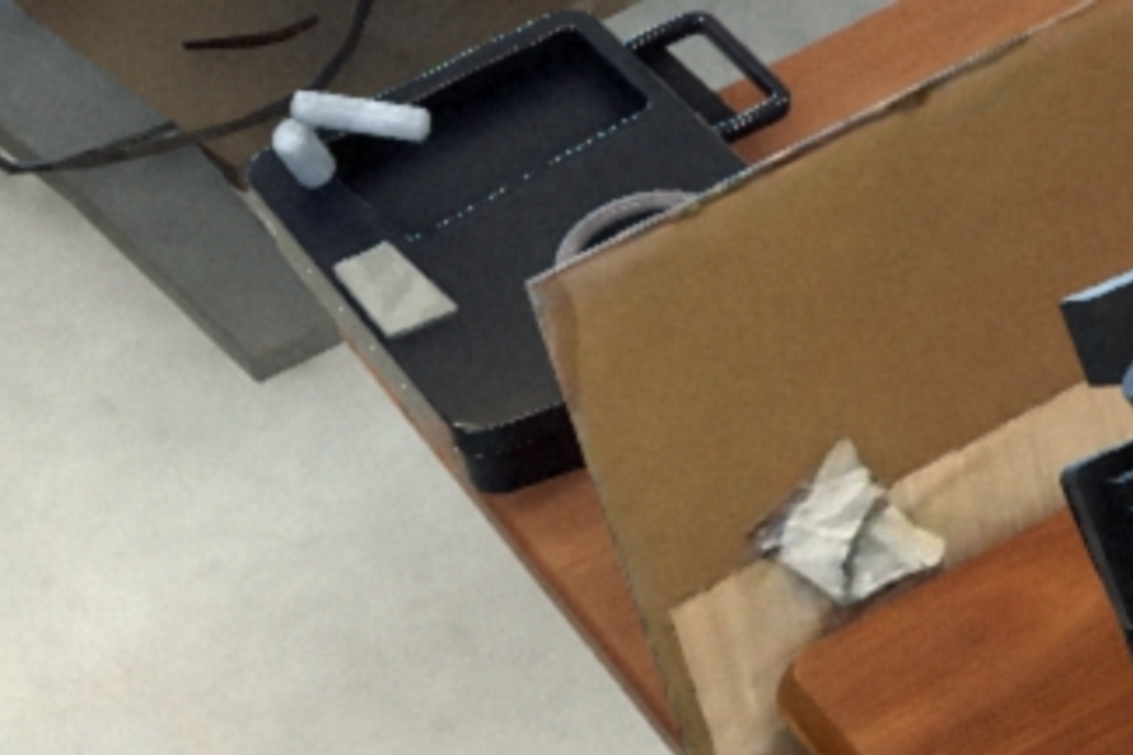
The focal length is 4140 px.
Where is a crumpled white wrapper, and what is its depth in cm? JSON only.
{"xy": [834, 543], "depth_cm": 144.1}
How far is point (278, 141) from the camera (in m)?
1.764
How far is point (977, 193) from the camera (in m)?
1.413
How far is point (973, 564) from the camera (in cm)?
145.5
